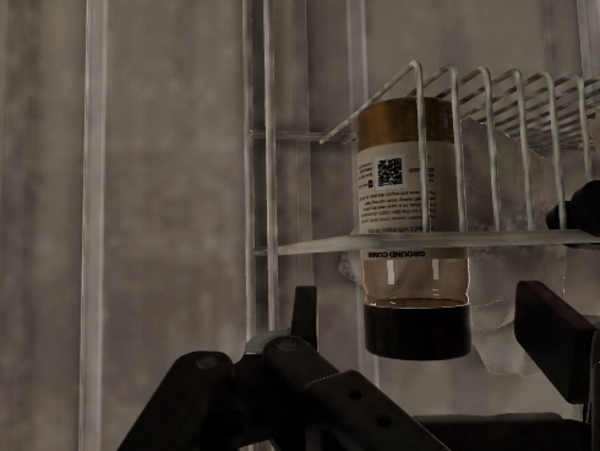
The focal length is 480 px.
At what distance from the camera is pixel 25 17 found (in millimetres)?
253

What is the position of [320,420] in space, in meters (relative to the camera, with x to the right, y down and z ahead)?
(0.004, 0.037, 0.092)

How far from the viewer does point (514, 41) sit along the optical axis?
0.31m

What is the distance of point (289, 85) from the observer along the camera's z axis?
0.27 meters

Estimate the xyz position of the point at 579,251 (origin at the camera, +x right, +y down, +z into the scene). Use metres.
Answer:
(0.163, 0.015, 0.273)

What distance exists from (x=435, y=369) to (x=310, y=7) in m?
0.23

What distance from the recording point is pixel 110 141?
0.819ft

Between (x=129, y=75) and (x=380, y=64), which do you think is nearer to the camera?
(x=129, y=75)

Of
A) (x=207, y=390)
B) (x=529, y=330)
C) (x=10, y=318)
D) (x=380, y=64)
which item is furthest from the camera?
(x=380, y=64)

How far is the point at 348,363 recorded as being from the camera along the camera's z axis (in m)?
0.28

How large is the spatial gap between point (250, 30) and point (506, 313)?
20.5cm

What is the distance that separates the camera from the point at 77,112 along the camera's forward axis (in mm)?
257

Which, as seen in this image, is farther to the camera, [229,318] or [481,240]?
[229,318]

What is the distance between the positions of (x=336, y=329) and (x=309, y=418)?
0.18 meters

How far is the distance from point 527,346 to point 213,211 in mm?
165

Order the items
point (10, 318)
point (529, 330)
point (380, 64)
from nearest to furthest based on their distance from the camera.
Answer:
1. point (529, 330)
2. point (10, 318)
3. point (380, 64)

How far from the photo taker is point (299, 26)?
0.28m

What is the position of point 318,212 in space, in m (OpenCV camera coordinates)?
(0.011, -0.008, 0.280)

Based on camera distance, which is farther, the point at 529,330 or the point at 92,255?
the point at 92,255

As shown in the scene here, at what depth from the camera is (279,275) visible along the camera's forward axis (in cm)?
26.2

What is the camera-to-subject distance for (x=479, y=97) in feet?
1.00

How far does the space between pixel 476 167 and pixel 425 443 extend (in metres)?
0.18
